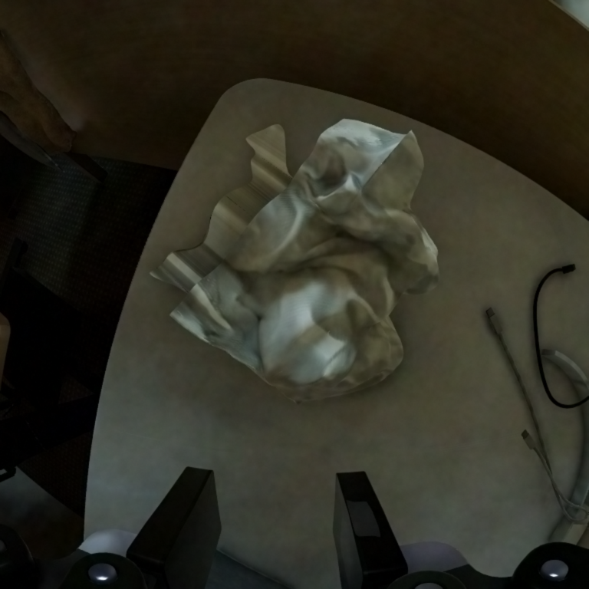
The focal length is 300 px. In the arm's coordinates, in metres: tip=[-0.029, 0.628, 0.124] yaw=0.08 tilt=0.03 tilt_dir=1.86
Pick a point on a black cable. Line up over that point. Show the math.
Black cable: pixel (564, 270)
Where the gripper would land: (290, 383)
Gap right in the image ≈ 0.317 m
Gap up in the image ≈ 0.105 m
Image right, in the arm's axes = (cos(yaw), sin(yaw)) = (cos(0.08), sin(0.08)) = (0.997, 0.080)
Image up, in the arm's axes = (-sin(yaw), cos(yaw)) = (-0.080, 0.997)
Move = gap right * image right + gap up * image up = 0.317 * (0.997, 0.080) + 0.105 * (-0.080, 0.997) = (0.308, 0.130) m
New position = tip + move = (-0.029, 0.628) + (0.308, 0.130) = (0.279, 0.758) m
Distance to move = sqrt(0.308^2 + 0.130^2) = 0.334 m
Lined up to begin with (within 0.02 m)? 0.334 >= 0.02, so no
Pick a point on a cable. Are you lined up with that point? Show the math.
Cable: pixel (492, 318)
Where the gripper would land: (290, 383)
Gap right in the image ≈ 0.197 m
Gap up in the image ≈ 0.053 m
Image right, in the arm's axes = (cos(yaw), sin(yaw)) = (cos(0.08), sin(0.08)) = (0.997, 0.080)
Image up, in the arm's axes = (-sin(yaw), cos(yaw)) = (-0.080, 0.997)
Move = gap right * image right + gap up * image up = 0.197 * (0.997, 0.080) + 0.053 * (-0.080, 0.997) = (0.192, 0.069) m
New position = tip + move = (-0.029, 0.628) + (0.192, 0.069) = (0.163, 0.697) m
Distance to move = sqrt(0.192^2 + 0.069^2) = 0.204 m
Lined up (within 0.02 m)? 0.204 >= 0.02, so no
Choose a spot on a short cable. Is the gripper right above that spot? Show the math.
Short cable: pixel (524, 435)
Where the gripper would land: (290, 383)
Gap right in the image ≈ 0.256 m
Gap up in the image ≈ -0.078 m
Image right, in the arm's axes = (cos(yaw), sin(yaw)) = (cos(0.08), sin(0.08)) = (0.997, 0.080)
Image up, in the arm's axes = (-sin(yaw), cos(yaw)) = (-0.080, 0.997)
Move = gap right * image right + gap up * image up = 0.256 * (0.997, 0.080) + (-0.078) * (-0.080, 0.997) = (0.261, -0.057) m
New position = tip + move = (-0.029, 0.628) + (0.261, -0.057) = (0.232, 0.571) m
Distance to move = sqrt(0.261^2 + (-0.057)^2) = 0.267 m
Lined up (within 0.02 m)? 0.267 >= 0.02, so no
